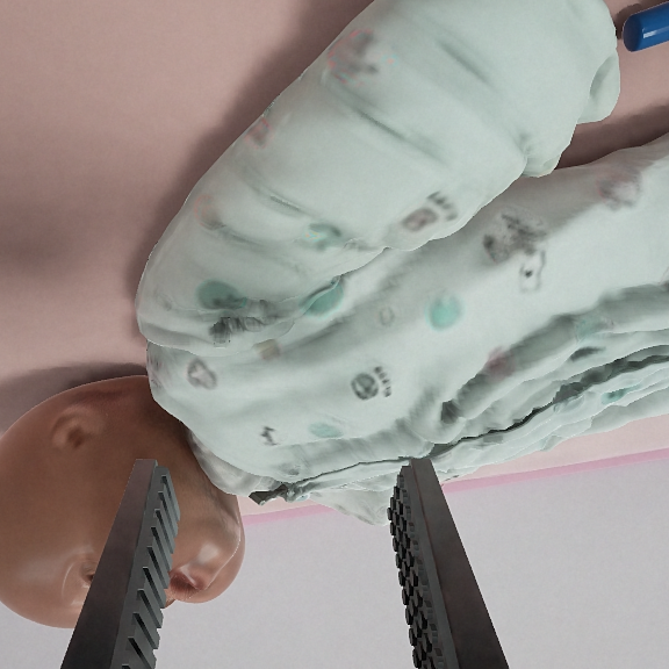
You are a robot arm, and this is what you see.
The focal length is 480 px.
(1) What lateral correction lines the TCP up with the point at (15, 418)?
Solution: Approximately 6.4 inches to the left.
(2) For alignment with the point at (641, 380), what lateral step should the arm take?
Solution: Roughly 5.5 inches to the right for the point at (641, 380).
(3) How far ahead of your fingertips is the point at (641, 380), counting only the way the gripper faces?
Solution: Around 2.4 inches forward.
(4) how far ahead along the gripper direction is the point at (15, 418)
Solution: 4.7 inches more.
